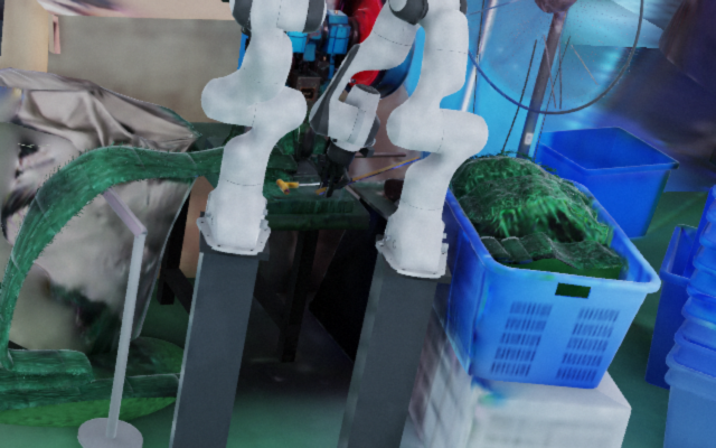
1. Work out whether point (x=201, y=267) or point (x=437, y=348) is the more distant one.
Point (x=437, y=348).
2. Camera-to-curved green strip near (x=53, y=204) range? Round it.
Roughly 4.0 m.
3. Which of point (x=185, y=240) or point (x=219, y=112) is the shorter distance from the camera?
Point (x=219, y=112).
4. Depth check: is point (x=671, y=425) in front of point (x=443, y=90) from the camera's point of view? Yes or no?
No.
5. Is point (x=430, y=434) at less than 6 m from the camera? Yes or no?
Yes.
